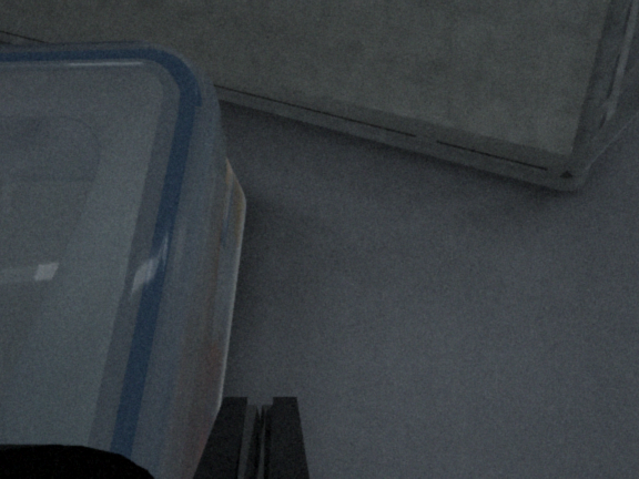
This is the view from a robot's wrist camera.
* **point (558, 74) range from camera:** 165 millimetres
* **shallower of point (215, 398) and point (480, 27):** point (215, 398)
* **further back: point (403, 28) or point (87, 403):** point (403, 28)
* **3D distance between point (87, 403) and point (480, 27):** 175 millimetres
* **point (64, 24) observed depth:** 195 millimetres
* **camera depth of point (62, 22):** 196 millimetres
